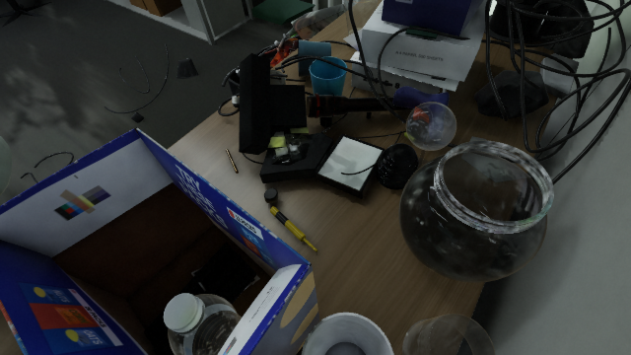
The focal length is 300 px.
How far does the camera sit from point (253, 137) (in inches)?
20.91

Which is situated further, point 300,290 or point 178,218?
point 178,218

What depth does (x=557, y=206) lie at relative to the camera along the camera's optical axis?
1.433 ft

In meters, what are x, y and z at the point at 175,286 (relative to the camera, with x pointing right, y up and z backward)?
(-0.209, -0.162, -0.442)

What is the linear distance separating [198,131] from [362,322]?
514mm

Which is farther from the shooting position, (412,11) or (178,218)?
(412,11)

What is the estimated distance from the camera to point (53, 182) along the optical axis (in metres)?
0.28

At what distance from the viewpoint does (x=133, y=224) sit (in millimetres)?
377

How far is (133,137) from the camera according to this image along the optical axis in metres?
0.31

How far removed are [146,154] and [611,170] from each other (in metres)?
0.52

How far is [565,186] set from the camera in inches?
17.70

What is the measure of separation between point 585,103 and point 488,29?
0.28 meters

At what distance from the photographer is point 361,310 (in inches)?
16.09

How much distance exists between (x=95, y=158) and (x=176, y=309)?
0.582 ft

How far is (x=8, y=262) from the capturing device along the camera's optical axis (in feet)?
0.83

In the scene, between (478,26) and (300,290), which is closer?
(300,290)

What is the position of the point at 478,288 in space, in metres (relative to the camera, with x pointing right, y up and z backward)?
(0.229, -0.155, -0.416)
